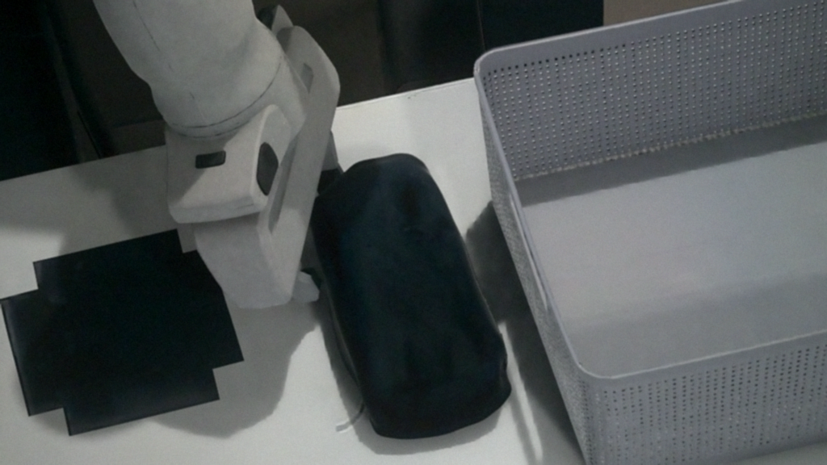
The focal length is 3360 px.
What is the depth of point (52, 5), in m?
2.70
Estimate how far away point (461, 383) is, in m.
2.15
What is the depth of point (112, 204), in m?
2.31
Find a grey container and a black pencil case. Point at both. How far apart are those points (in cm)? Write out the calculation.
Grey container: pixel (686, 339), depth: about 220.1 cm
Black pencil case: pixel (394, 329), depth: about 216.0 cm
Gap across the image: about 19.1 cm
Depth gap = 220.1 - 216.0 = 4.1 cm
Total distance = sqrt(gap across the image^2 + depth gap^2) = sqrt(19.1^2 + 4.1^2) = 19.5 cm
